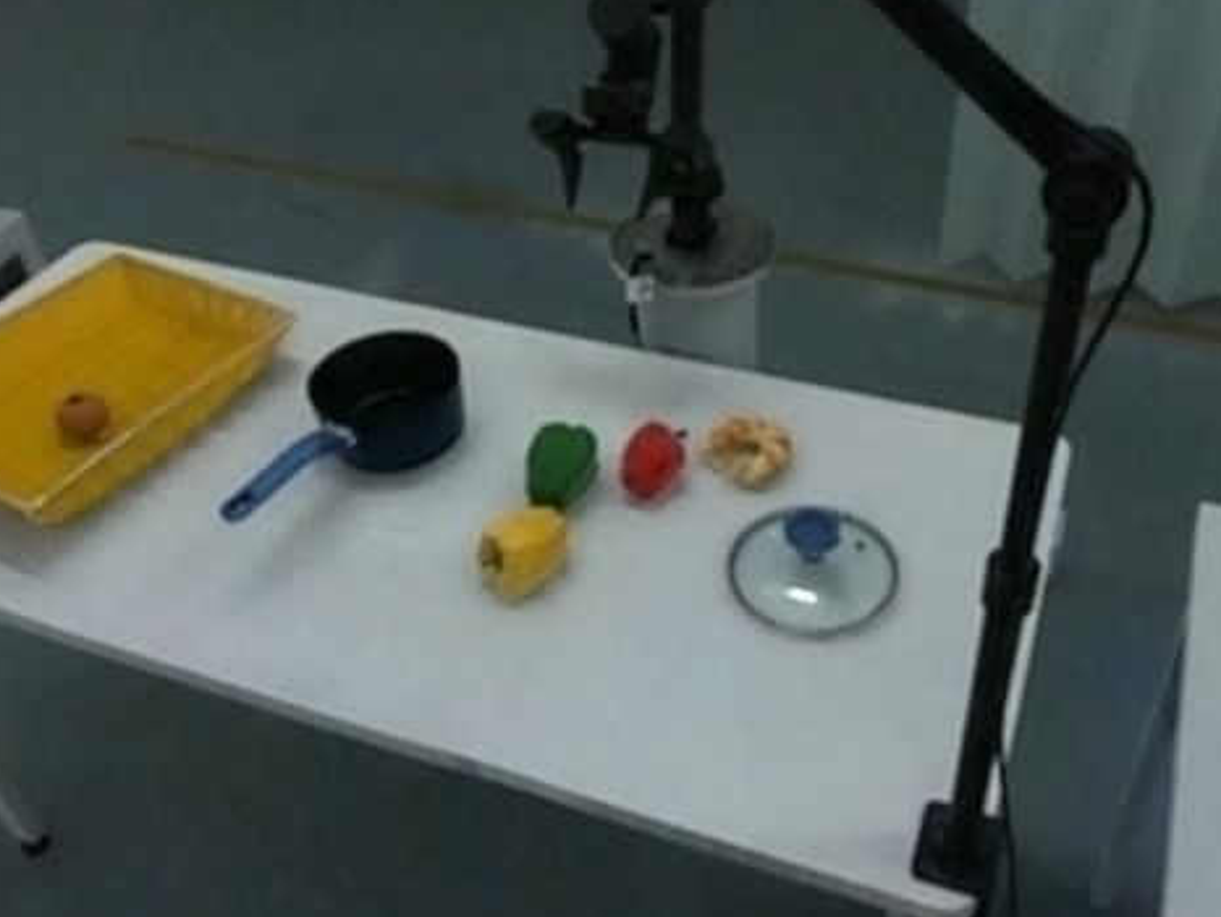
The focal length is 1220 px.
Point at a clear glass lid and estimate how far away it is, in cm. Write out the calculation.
Location: (852, 559)
Opposite edges: (726, 571), (898, 571)
Span in the image = 898 - 726 = 172 px
Real span ~ 17.2 cm
Depth = focal length * real span / span in the image = 1220 * 17.2 / 172 = 122.0 cm
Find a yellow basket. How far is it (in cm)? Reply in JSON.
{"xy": [142, 373], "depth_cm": 150.8}
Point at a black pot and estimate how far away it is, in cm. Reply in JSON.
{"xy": [386, 378], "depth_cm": 146.3}
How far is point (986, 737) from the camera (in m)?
0.869
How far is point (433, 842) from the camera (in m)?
1.842
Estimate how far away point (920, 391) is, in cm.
262.3
